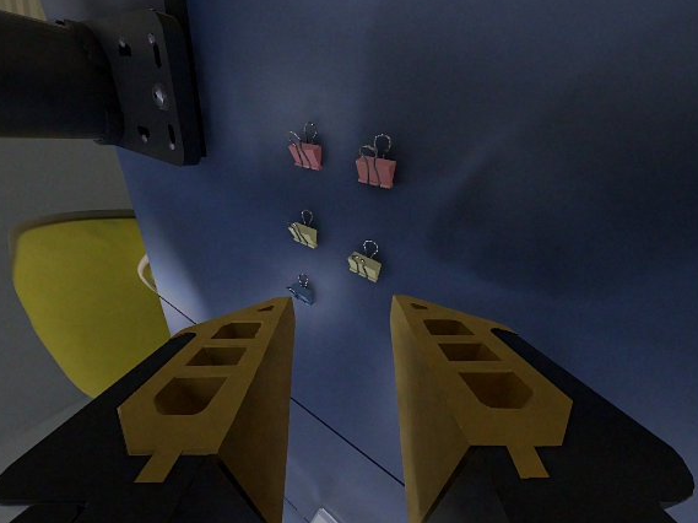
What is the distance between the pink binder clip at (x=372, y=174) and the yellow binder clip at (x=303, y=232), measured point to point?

5 centimetres

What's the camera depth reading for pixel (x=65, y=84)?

15 centimetres

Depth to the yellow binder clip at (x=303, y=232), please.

13 centimetres

